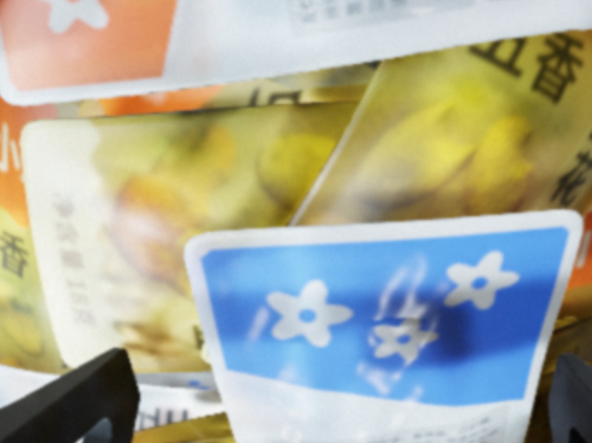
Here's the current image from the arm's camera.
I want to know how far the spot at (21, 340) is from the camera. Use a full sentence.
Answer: The spot at (21, 340) appears at a camera distance of 146mm.
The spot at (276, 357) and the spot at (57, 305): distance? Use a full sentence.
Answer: As the crow flies, the spot at (276, 357) to the spot at (57, 305) is 48mm.
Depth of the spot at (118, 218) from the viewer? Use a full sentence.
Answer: The spot at (118, 218) lies at roughly 111mm from the camera.
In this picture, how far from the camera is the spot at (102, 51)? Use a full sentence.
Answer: From the lens, the spot at (102, 51) is about 92mm away.
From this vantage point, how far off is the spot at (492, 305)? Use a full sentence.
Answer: The spot at (492, 305) sits 105mm from the camera.
